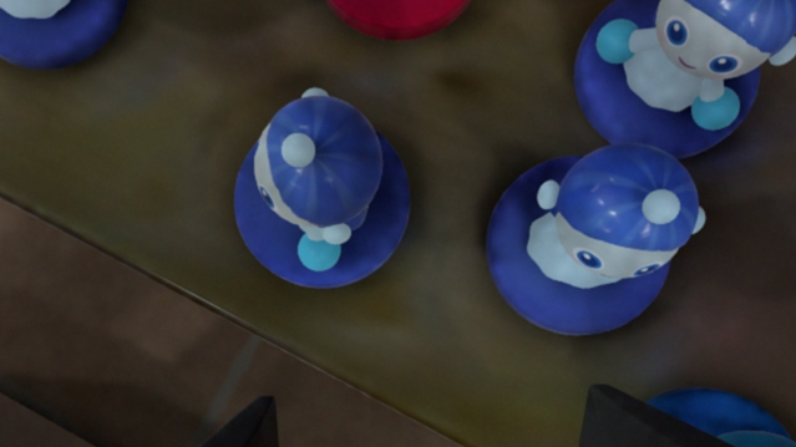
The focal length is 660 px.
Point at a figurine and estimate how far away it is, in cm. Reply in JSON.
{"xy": [582, 254], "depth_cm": 13.1}
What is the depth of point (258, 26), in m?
0.180
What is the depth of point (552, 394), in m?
0.167
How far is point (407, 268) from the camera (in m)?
0.172
